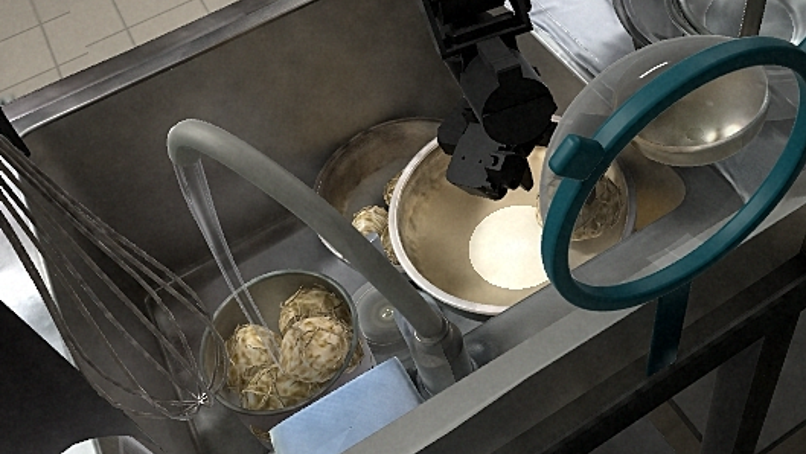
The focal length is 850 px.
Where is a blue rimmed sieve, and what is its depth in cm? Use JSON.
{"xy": [614, 224], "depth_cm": 52.1}
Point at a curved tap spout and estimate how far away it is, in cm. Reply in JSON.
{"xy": [438, 357], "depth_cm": 59.0}
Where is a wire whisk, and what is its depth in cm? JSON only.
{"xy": [66, 200], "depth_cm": 25.8}
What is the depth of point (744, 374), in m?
0.854
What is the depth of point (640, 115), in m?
0.380
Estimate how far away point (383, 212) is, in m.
1.067
